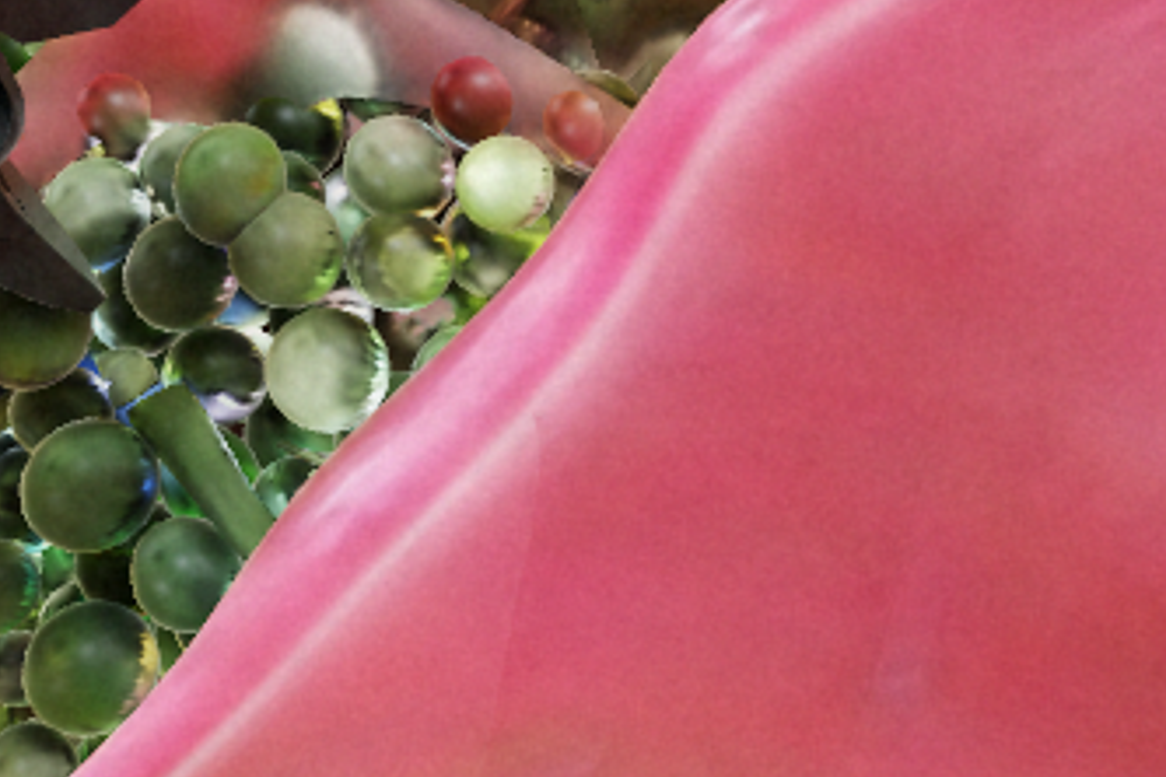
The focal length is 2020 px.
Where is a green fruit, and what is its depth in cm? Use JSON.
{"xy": [236, 159], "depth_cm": 34.1}
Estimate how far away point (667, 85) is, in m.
0.219
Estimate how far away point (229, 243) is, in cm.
34.6
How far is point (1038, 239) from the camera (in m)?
0.221
